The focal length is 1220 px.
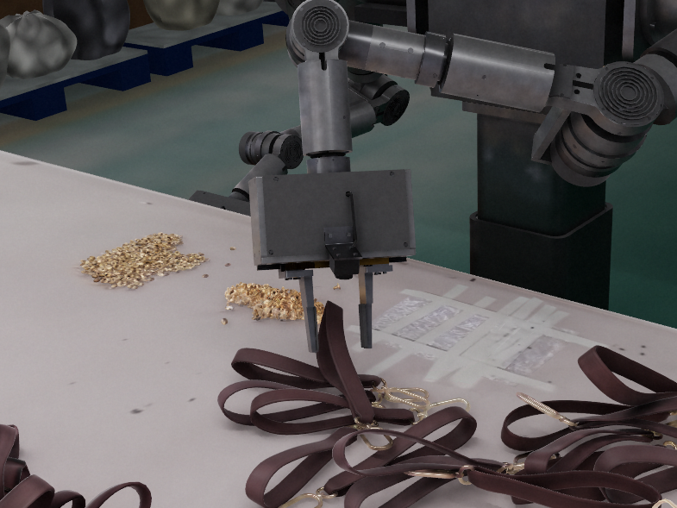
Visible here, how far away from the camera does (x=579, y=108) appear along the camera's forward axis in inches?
48.85

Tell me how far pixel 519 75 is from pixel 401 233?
19.7 centimetres

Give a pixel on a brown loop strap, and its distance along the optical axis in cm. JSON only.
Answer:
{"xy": [337, 355], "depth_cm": 117.7}

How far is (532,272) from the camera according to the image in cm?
177.7

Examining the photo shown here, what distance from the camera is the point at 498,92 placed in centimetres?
122.2

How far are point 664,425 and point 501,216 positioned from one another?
729mm

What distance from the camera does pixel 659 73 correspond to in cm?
129.3

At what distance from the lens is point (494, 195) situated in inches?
70.24

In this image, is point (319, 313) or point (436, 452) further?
point (319, 313)

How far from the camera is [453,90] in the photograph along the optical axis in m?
1.227

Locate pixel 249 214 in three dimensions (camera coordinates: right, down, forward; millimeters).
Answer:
(-136, -61, 1871)

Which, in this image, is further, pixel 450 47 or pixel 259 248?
pixel 450 47

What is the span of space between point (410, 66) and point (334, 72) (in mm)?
92

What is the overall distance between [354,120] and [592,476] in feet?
4.028

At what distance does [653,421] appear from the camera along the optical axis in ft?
3.693

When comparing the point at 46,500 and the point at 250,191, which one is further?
the point at 250,191

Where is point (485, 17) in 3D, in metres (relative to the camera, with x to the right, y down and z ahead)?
(0.197, -0.319, 1.678)

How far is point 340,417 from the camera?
1.156m
